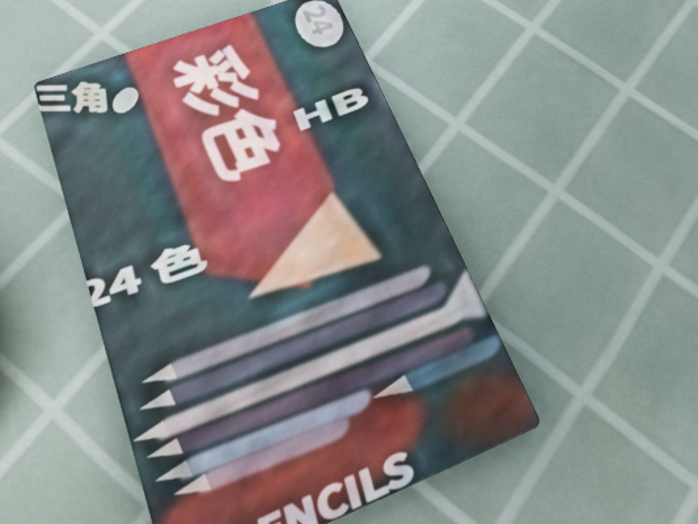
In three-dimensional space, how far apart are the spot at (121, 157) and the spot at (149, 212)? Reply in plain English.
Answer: Just about 18 mm.
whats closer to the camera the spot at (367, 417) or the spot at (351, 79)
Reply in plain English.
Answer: That's the spot at (367, 417).
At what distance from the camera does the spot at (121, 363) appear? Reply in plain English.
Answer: 117 mm or so.
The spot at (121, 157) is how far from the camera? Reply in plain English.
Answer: It's about 129 mm away.
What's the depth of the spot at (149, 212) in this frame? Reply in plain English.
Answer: Roughly 126 mm from the viewpoint.
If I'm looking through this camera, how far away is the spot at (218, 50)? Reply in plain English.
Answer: About 140 mm.
